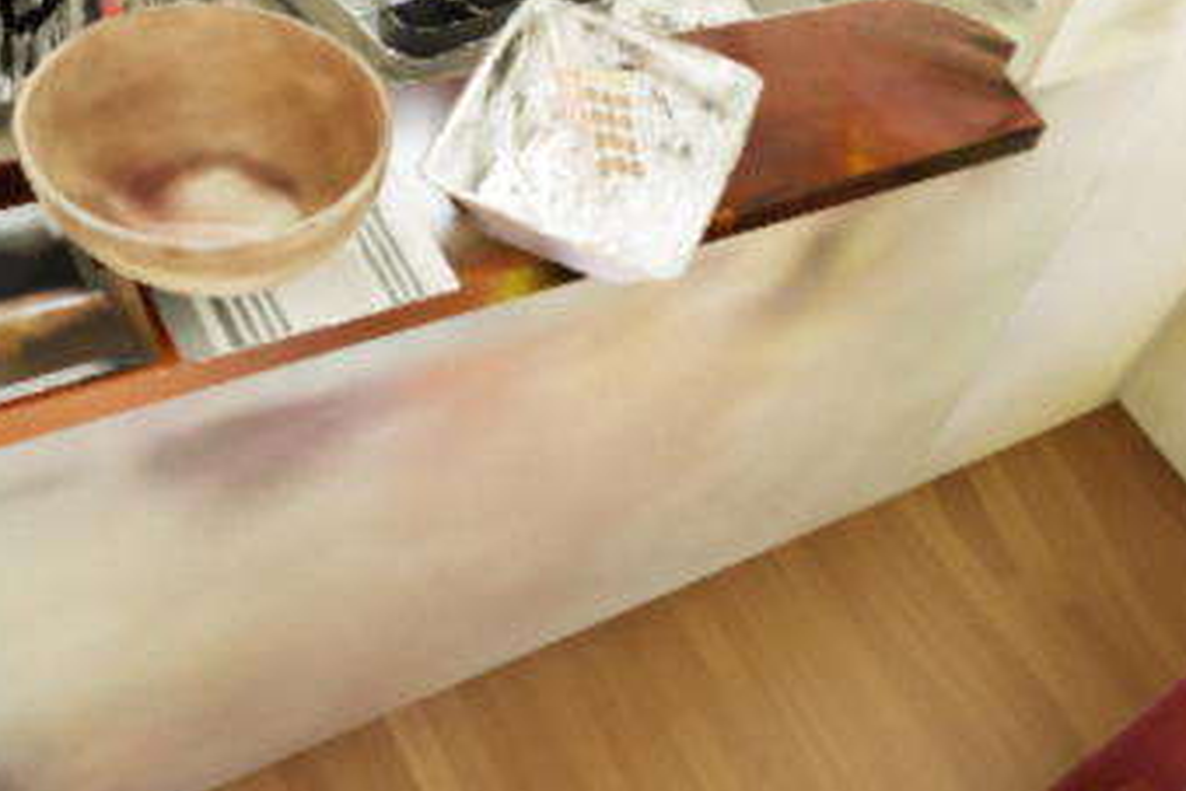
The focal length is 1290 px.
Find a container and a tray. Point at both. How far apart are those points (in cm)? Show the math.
Container: pixel (673, 127), depth ≈ 134.0 cm
Tray: pixel (722, 85), depth ≈ 133.3 cm
Gap across the image ≈ 6.6 cm
Depth gap = 134.0 − 133.3 = 0.7 cm
Straight-line distance = √(gap across the image² + depth gap²) = √(6.6² + 0.7²) = 6.6 cm
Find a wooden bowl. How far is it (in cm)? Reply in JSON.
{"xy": [187, 162], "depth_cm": 113.7}
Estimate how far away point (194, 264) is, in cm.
96.4
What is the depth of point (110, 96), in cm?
108.7
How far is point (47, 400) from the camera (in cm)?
100.1
